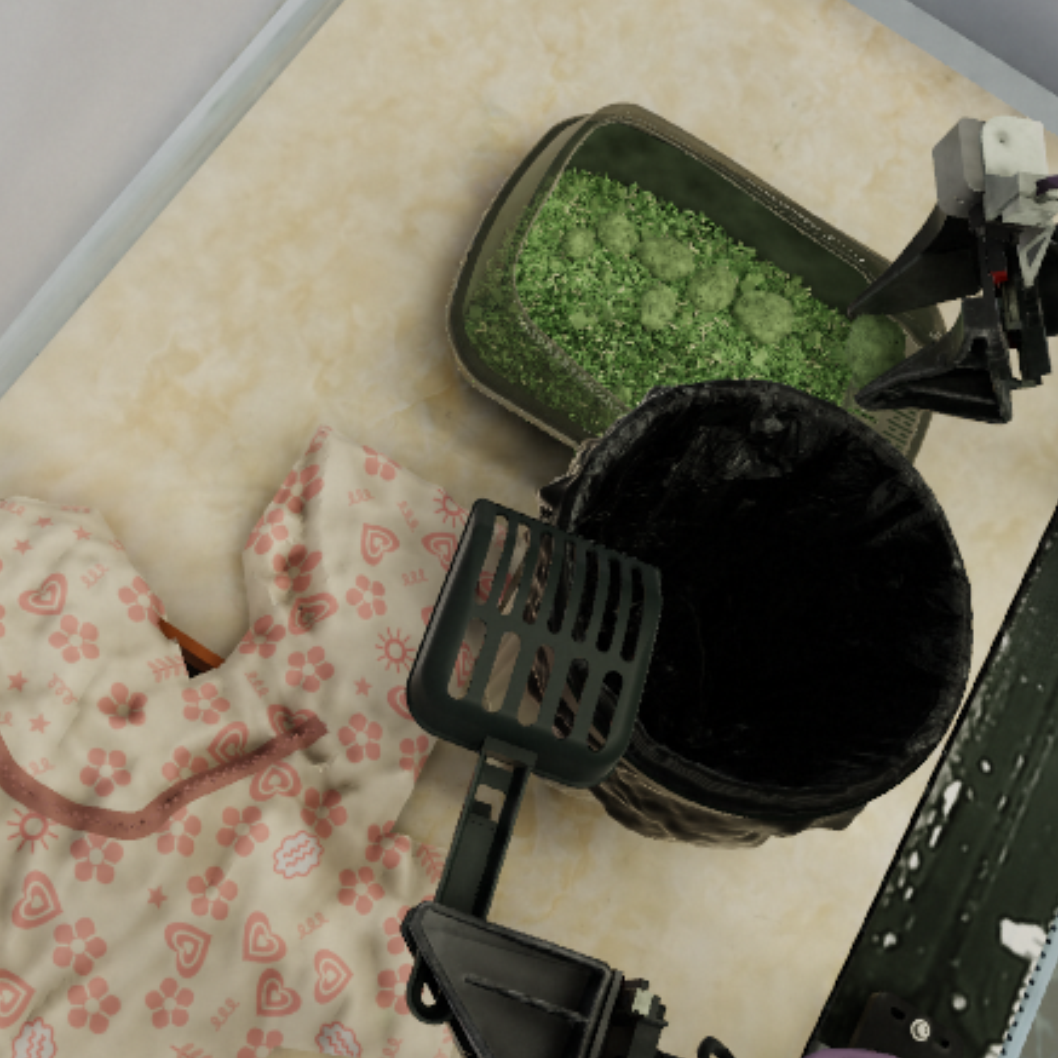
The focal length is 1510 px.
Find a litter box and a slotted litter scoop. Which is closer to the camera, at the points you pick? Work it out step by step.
Litter box: pixel (533, 369), depth ≈ 104.7 cm
Slotted litter scoop: pixel (480, 867), depth ≈ 63.4 cm
Compare the depths: 63.4 < 104.7
Closer to the camera: slotted litter scoop
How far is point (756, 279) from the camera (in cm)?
119.3
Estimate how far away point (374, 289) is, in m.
1.143
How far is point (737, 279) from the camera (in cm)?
119.0
